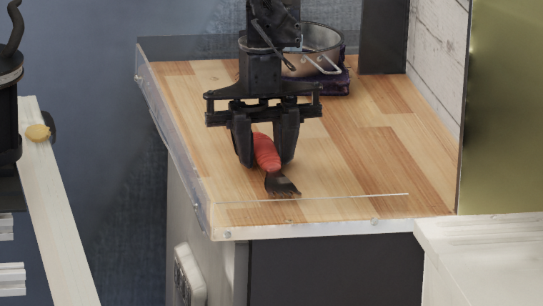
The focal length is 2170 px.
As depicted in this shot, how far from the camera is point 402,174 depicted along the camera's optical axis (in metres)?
1.837

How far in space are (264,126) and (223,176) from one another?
0.124 meters

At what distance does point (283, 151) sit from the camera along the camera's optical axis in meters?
1.828

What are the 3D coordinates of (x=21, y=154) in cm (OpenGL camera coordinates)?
(-20.8, -0.1, -181.2)

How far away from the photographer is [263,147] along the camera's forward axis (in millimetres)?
1832

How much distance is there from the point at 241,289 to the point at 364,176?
0.514ft

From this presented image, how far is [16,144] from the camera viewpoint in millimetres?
1794

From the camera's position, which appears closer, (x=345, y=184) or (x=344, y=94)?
(x=345, y=184)

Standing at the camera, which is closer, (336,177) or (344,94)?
(336,177)

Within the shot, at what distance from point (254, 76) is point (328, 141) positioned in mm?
131

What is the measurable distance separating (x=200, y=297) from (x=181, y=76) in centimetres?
26.2

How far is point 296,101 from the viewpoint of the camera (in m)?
1.822

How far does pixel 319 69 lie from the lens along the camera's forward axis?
2007 millimetres

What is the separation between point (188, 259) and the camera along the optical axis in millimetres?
1935

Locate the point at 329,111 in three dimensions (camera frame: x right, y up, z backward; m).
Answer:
(0.053, 0.037, -1.970)

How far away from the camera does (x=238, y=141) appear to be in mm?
1816

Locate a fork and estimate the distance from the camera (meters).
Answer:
(272, 159), 1.815 meters
